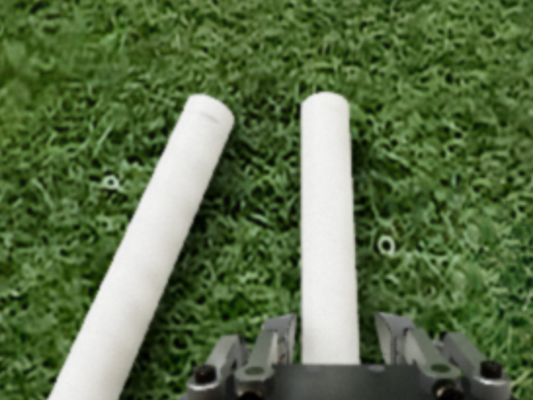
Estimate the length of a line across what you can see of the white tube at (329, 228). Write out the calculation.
True size: about 2.7 cm
Opposite edges: (302, 228), (353, 228)
Apparent size = 353 - 302 = 51 px
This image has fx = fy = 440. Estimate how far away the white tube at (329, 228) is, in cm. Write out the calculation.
Depth = focal length * true size / apparent size = 440 * 2.7 / 51 = 23.3 cm
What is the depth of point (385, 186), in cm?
27.9
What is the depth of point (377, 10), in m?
0.324
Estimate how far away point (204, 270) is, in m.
0.259
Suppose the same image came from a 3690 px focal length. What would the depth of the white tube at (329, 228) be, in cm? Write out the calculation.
Depth = focal length * true size / apparent size = 3690 * 2.7 / 51 = 195.4 cm
